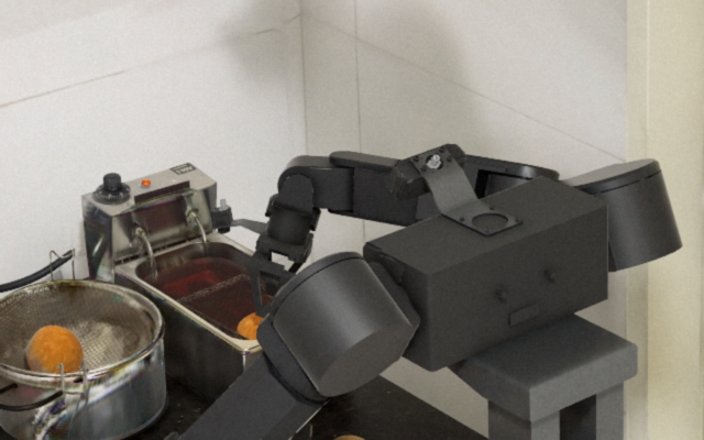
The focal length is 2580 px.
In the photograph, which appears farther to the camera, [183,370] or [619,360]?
[183,370]

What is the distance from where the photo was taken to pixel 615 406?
2816mm

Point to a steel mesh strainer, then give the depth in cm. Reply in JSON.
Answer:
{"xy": [95, 310], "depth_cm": 359.4}

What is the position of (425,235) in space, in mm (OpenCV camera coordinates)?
(79, 17, 2784)

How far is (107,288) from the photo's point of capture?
11.789ft

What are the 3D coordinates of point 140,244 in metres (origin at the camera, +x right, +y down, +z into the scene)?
(-0.300, 0.035, 3.660)

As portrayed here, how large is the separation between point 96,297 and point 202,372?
20.4 centimetres

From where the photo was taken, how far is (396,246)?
276.3 cm

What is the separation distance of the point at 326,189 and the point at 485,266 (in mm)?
675

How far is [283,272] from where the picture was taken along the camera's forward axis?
3399mm

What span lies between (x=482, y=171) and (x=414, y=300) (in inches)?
23.14

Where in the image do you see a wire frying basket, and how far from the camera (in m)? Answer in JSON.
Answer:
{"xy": [207, 319], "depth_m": 3.513}

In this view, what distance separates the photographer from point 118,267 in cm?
363.5

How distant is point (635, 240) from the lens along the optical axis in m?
2.88

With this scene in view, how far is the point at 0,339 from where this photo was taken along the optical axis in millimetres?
3525

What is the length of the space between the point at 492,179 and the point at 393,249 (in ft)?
1.78

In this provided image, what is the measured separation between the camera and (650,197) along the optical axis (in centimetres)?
289.2

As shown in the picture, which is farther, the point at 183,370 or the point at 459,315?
the point at 183,370

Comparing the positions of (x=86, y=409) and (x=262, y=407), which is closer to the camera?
(x=262, y=407)

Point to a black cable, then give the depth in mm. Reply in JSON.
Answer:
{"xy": [46, 272], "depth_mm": 3770}
